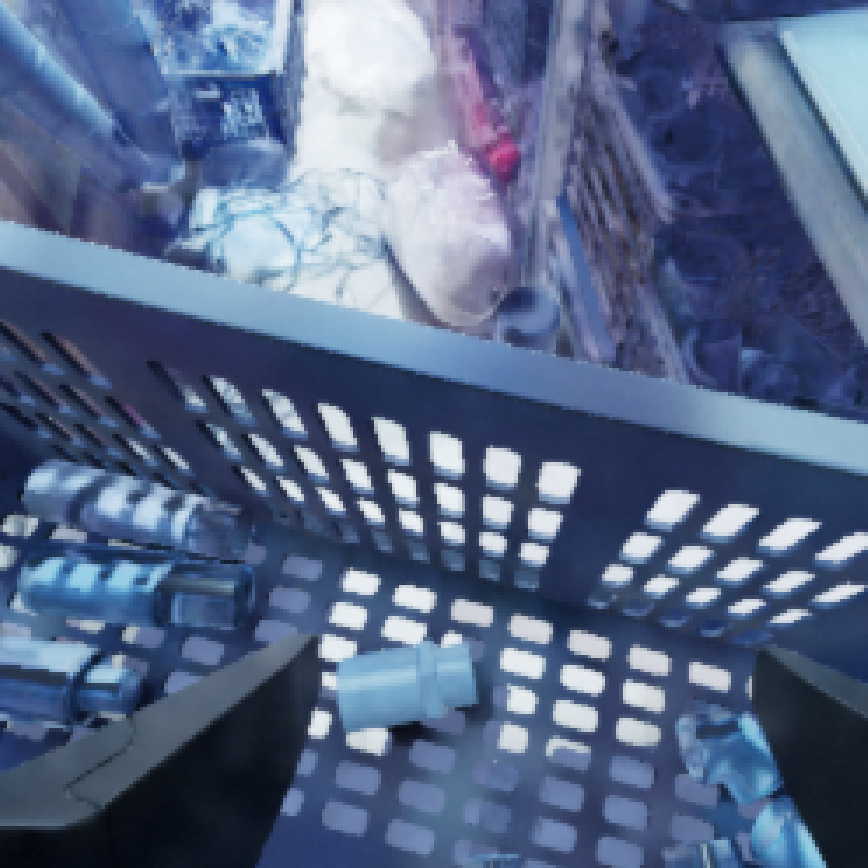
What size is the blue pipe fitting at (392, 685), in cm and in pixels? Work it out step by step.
Real size ≈ 5.5 cm
Opposite edges: (336, 695), (471, 673)
Size in pixels = √((471 - 336)² + (695 - 673)²) = 137 px
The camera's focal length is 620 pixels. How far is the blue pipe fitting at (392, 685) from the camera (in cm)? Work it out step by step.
Depth = focal length · real size / size in pixels = 620 · 5.5 / 137 = 24.9 cm
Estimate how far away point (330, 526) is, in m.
0.29
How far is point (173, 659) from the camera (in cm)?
28.3
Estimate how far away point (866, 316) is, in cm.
29.5
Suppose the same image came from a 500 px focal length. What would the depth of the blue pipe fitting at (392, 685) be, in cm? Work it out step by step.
Depth = focal length · real size / size in pixels = 500 · 5.5 / 137 = 20.1 cm
